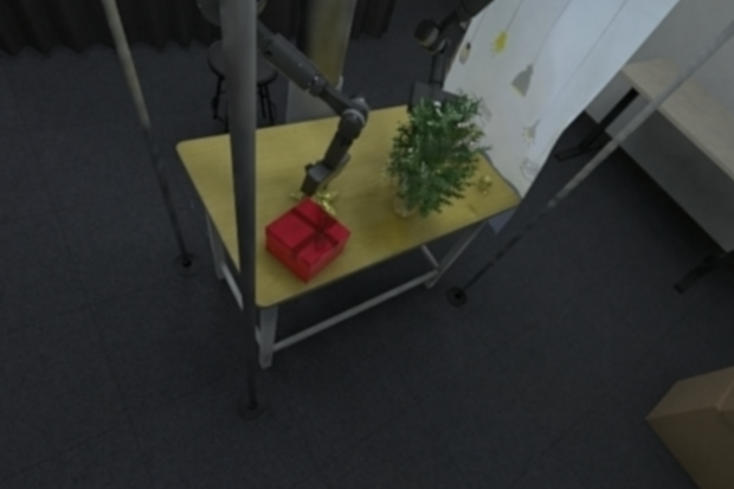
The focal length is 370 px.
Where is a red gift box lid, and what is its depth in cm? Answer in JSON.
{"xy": [317, 237], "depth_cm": 92.0}
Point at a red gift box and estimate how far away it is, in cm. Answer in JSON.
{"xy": [296, 269], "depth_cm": 95.1}
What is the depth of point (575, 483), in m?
1.705
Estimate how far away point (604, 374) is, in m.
2.062
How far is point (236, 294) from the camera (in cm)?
149.5
